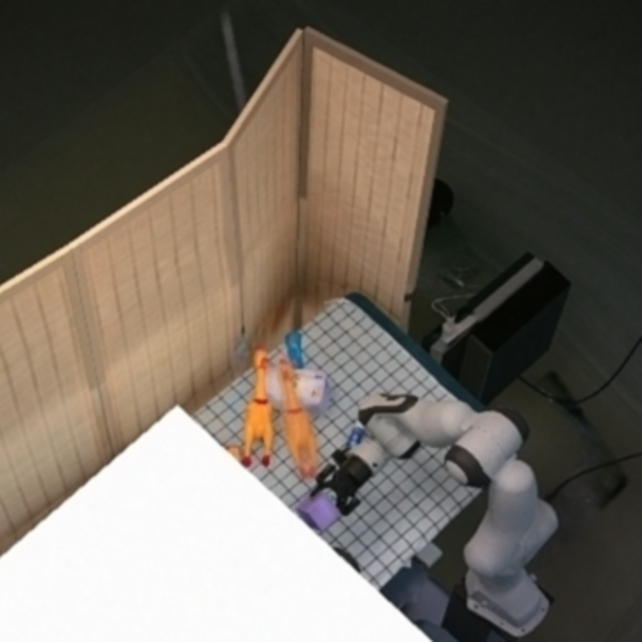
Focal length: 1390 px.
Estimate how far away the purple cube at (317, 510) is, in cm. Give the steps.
Real size ≈ 9.4 cm
Endpoints: (304, 497), (330, 523)
Size in pixels = √((330 - 304)² + (523 - 497)²) = 37 px
Distance from the camera = focal length · real size / size in pixels = 1390 · 9.4 / 37 = 353.1 cm
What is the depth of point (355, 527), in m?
3.817
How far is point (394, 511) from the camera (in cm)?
383.4
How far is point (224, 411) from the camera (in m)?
4.014
